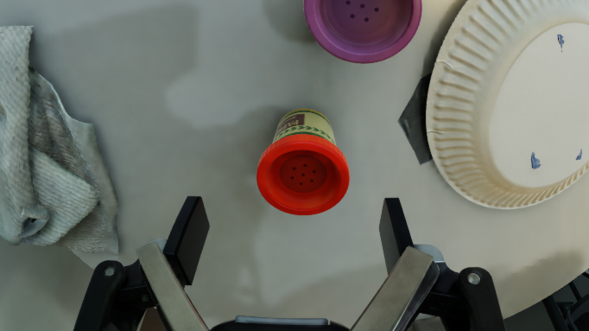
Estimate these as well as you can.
is point <28, 183> left of the jaws
(Y/N) -> Y
How far is the fingertip position from the white paper plate seen at <514, 105>? No need to be exact. Don't use digits. -> sixteen centimetres
Given the gripper's current pointing direction, how far ahead of the fingertips is point <51, 159>? No need to be exact. Don't use digits. -> four centimetres
In the direction the gripper is pointing, how far off is point <141, 1>? No need to be exact. Don't use digits. -> seven centimetres
Tool tip moves 3 centimetres along its heading. Still short of point <28, 183> afterwards? (Y/N) -> N
